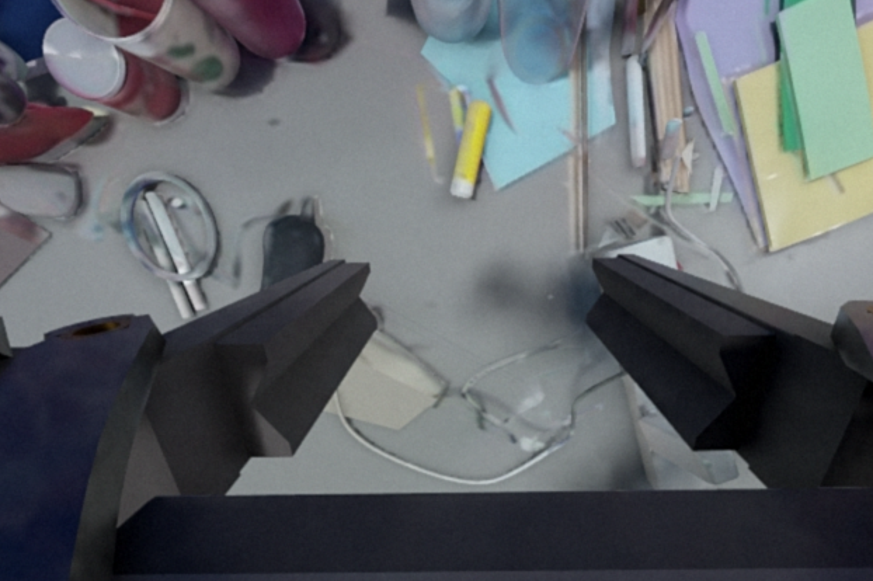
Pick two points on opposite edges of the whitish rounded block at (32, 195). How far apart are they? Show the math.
True size: about 4.1 cm
Edge pixels: (32, 164), (32, 215)
Size in pixels = 215 - 164 = 51 px
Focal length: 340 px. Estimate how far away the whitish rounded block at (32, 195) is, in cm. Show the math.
Distance from the camera = focal length * true size / size in pixels = 340 * 4.1 / 51 = 27.3 cm
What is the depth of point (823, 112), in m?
0.27
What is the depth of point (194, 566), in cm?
1.9
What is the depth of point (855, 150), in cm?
27.5
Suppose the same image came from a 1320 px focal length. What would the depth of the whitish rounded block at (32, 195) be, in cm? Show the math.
Distance from the camera = focal length * true size / size in pixels = 1320 * 4.1 / 51 = 106.1 cm
